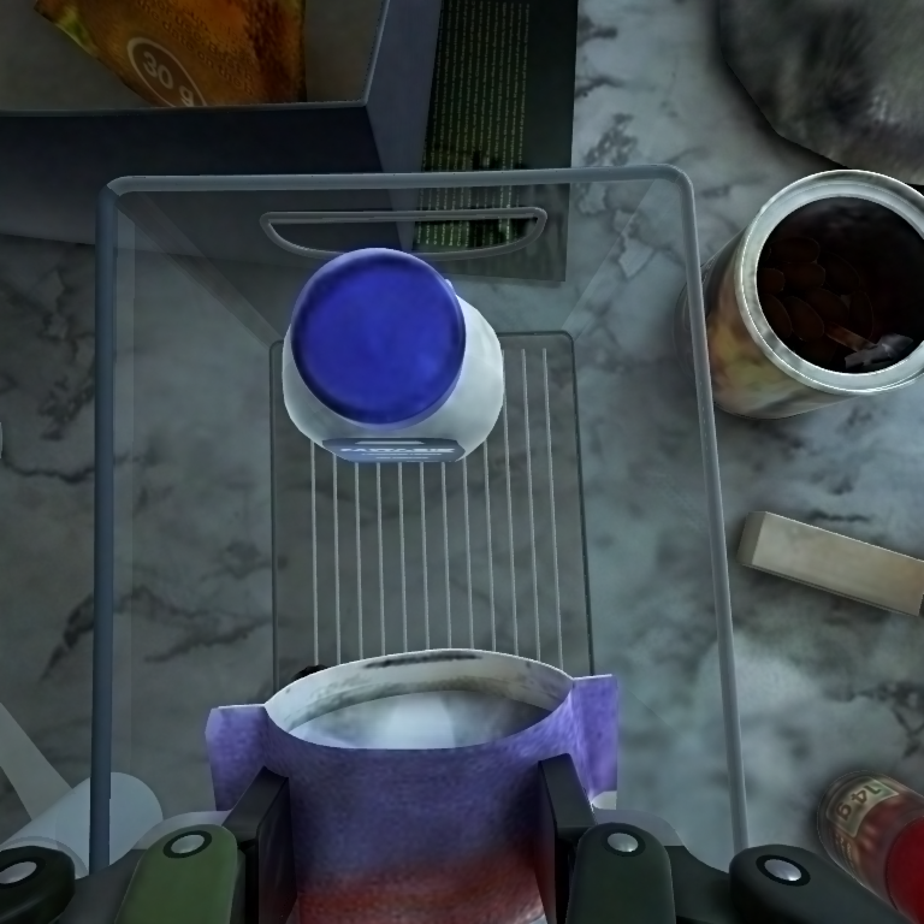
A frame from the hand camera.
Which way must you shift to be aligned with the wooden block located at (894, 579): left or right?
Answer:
right
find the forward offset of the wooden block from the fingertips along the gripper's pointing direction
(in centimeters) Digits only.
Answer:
12.8
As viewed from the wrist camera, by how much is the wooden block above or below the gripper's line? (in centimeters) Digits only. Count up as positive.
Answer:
1.8
